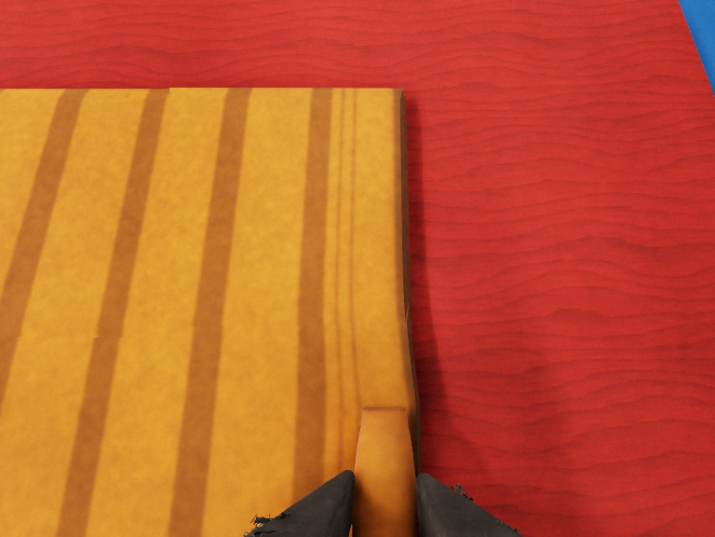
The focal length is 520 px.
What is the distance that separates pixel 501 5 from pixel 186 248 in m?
0.138

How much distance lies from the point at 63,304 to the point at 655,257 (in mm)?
163

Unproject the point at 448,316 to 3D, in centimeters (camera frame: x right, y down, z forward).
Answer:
(2.5, 1.3, 14.3)

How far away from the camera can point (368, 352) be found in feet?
0.427

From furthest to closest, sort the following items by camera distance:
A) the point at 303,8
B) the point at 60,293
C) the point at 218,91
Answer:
the point at 303,8 → the point at 218,91 → the point at 60,293

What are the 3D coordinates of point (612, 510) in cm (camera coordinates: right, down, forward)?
(6.2, 5.9, 12.3)

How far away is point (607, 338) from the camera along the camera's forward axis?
5.45 inches

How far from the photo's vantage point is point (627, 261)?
0.480 ft

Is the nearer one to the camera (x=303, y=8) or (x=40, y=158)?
(x=40, y=158)

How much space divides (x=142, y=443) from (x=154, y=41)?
0.441ft

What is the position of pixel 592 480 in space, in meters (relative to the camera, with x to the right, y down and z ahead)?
(0.059, 0.053, 0.126)

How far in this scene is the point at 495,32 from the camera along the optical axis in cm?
18.0

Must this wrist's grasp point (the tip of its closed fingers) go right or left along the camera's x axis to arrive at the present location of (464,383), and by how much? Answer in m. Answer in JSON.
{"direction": "right", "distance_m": 0.022}

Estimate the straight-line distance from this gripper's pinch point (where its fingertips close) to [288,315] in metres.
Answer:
0.050

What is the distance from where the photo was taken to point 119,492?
0.123 metres

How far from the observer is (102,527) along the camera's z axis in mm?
121

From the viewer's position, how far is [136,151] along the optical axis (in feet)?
0.515

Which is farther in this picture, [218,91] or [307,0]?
[307,0]

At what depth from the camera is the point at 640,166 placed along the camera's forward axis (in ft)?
0.517

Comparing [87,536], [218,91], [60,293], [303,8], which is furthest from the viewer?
[303,8]

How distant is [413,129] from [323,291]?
0.211ft

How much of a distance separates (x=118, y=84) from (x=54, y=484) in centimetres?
12.3

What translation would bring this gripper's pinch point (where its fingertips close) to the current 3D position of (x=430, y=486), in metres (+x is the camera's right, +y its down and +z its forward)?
(0.008, -0.007, -0.012)

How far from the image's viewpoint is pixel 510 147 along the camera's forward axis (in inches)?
6.38

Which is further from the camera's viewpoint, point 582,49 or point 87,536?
point 582,49

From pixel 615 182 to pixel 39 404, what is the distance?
0.169 metres
